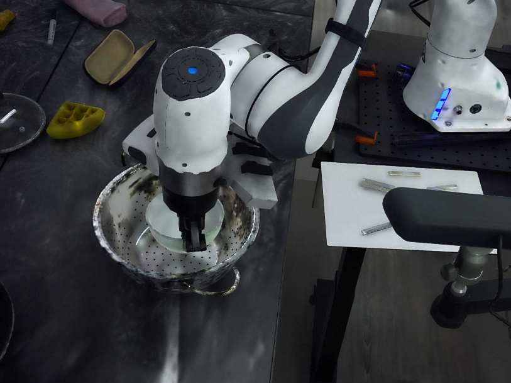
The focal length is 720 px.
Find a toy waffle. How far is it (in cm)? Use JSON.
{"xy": [70, 115], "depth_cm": 131.6}
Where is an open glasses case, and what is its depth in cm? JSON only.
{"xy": [111, 68], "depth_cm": 146.6}
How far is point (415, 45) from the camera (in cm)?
164.9
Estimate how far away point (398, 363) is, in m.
2.32
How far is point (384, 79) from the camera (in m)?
1.52
